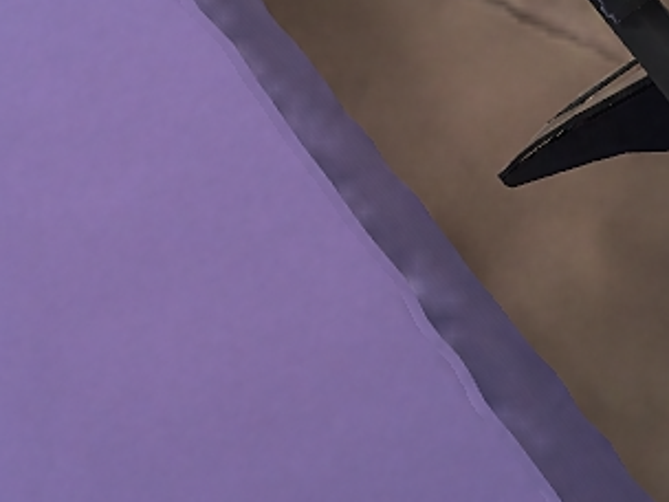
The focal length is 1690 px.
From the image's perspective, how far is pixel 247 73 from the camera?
0.21 metres

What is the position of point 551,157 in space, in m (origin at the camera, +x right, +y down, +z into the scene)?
(0.035, -0.015, 0.277)

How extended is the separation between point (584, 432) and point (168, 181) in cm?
8.5

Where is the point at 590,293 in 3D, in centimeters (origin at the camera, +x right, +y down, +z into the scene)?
(4.9, 0.8, 33.2)

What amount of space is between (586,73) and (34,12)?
14.9cm

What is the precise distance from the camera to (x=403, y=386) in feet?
0.70

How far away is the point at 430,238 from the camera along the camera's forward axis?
0.26 meters

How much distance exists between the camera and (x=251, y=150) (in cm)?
21.2

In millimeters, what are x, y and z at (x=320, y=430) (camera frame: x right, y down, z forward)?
(-2, 22, 212)

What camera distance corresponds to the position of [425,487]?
0.21m

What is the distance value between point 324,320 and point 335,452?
16 mm

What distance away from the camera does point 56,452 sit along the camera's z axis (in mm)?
211

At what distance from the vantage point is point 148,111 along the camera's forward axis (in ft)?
0.69

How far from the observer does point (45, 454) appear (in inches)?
8.30

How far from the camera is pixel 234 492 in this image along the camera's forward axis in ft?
0.69
